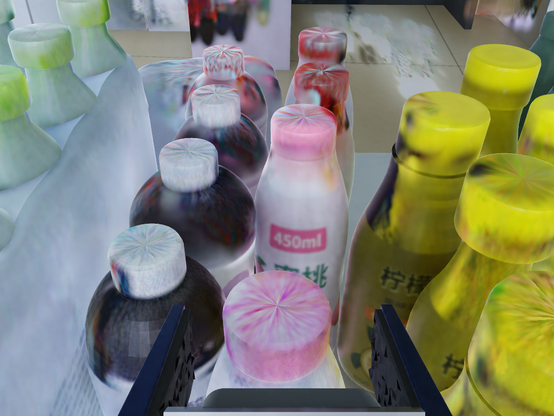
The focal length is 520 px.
1. what depth is the spot at pixel <38, 187> at
Around 228 mm.
2. Distance, the spot at pixel <192, 295> to the spot at pixel <38, 187>?
My estimate is 84 mm.
3. Can you tell how far the spot at pixel <547, 64> is from the camera?
Close to 380 mm.
4. Tell me the distance from the viewpoint to the spot at pixel <422, 206>.
Approximately 270 mm.
5. Compared with the spot at pixel <390, 182>, is the spot at pixel <529, 249> farther from the camera?
no
6. How far back from the lens is the spot at pixel <12, 194>?
Somewhere near 226 mm.
7. The spot at pixel <529, 249> and the spot at pixel <547, 64>: distance?
About 236 mm, straight-line.
8. Camera-to-spot at pixel <192, 295> range?
226 mm from the camera.
